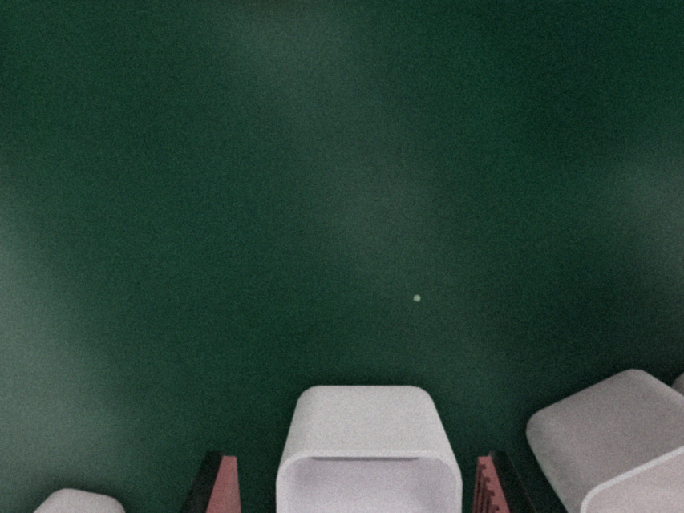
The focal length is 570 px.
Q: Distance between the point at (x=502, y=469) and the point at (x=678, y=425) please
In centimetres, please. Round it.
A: 5
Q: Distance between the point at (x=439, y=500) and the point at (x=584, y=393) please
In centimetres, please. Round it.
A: 6
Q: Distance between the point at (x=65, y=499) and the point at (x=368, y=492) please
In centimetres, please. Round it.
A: 9
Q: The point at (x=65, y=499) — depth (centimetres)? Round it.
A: 18
